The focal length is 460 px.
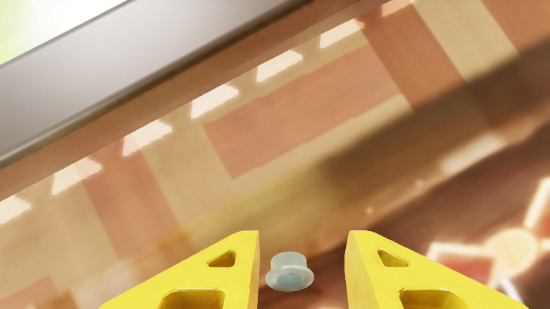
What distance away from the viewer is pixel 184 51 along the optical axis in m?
0.078

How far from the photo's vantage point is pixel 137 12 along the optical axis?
0.261 ft

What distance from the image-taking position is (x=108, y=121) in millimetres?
81

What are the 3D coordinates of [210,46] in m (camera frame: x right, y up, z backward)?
(-0.011, 0.018, -0.078)

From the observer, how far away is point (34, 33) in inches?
5.17

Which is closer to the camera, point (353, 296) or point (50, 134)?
point (50, 134)

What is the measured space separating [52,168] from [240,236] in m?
0.060

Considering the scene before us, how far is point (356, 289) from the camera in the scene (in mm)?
98

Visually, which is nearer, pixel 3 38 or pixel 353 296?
pixel 353 296

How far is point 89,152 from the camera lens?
12.8cm

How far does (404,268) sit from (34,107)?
7.2cm

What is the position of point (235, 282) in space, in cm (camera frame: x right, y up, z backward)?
(-0.7, -2.3, -8.5)

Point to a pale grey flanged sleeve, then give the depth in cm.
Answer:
[286, 266], 12.0 cm

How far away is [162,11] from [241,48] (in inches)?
0.59

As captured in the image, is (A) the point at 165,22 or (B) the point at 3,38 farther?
(B) the point at 3,38

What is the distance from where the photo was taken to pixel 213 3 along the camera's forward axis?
0.080m

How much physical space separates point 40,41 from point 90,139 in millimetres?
64

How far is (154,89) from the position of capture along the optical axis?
7.9cm
